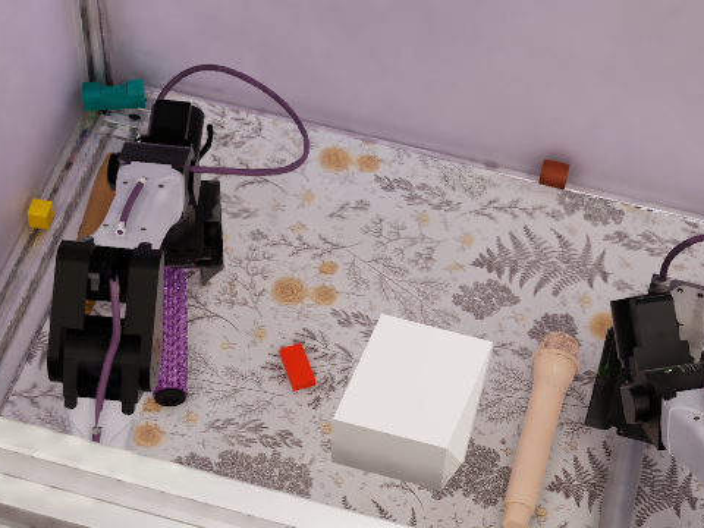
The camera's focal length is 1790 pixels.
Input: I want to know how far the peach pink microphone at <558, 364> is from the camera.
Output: 1.93 m from the camera.
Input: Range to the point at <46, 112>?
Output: 2.12 m or so.
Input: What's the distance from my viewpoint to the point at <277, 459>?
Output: The camera is 1.90 m from the point at <277, 459>.
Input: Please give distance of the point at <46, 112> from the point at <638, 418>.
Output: I get 0.88 m.
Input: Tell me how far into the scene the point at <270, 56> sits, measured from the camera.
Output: Around 2.14 m.
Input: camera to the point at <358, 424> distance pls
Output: It's about 0.76 m away.
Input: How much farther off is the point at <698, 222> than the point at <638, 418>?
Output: My estimate is 0.57 m.
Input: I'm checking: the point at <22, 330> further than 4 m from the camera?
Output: No.
